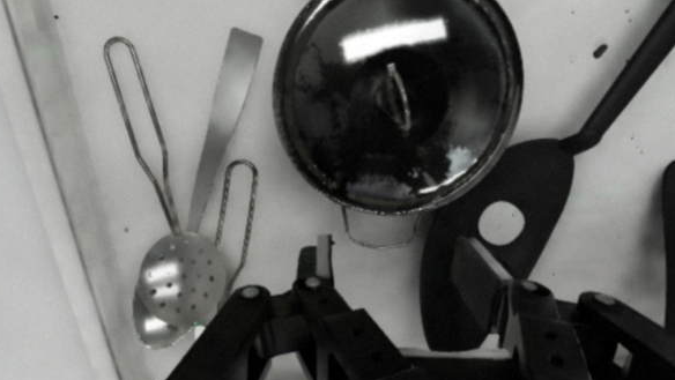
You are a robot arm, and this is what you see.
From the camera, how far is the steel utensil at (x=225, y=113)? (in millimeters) 189
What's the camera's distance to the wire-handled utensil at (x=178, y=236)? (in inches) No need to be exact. 8
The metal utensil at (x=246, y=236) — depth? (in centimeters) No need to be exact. 21
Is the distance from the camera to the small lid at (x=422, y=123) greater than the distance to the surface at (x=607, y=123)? no
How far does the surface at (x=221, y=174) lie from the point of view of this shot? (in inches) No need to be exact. 8
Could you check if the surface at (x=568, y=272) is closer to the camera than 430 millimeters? yes
